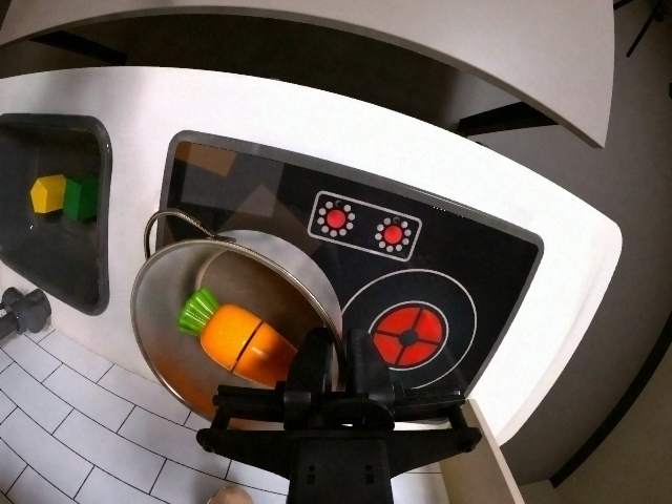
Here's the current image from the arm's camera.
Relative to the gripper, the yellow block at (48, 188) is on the left.
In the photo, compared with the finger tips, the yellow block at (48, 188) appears higher.
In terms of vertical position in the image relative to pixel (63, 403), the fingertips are further up.
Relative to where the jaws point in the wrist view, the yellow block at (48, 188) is 9.2 cm up.
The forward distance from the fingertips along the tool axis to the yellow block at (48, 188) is 8.6 cm.
